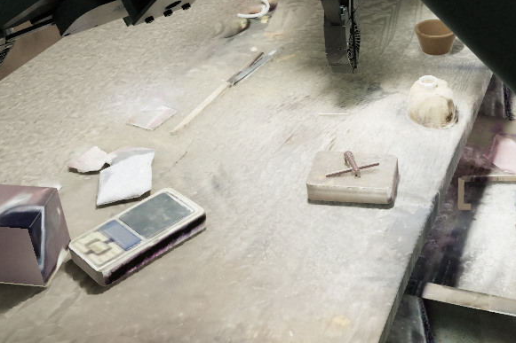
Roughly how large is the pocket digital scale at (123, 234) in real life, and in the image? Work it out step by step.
Physical size: about 11.9 cm
Edges: (81, 268), (192, 201)
Apparent size = sqrt((192 - 81)^2 + (268 - 201)^2) = 130 px
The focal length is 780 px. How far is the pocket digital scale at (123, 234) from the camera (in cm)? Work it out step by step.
Depth = focal length * physical size / apparent size = 780 * 11.9 / 130 = 71.4 cm
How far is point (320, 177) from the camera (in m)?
0.769
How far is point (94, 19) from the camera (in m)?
0.483
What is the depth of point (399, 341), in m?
0.748
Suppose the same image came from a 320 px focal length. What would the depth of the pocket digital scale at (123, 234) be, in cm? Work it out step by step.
Depth = focal length * physical size / apparent size = 320 * 11.9 / 130 = 29.3 cm
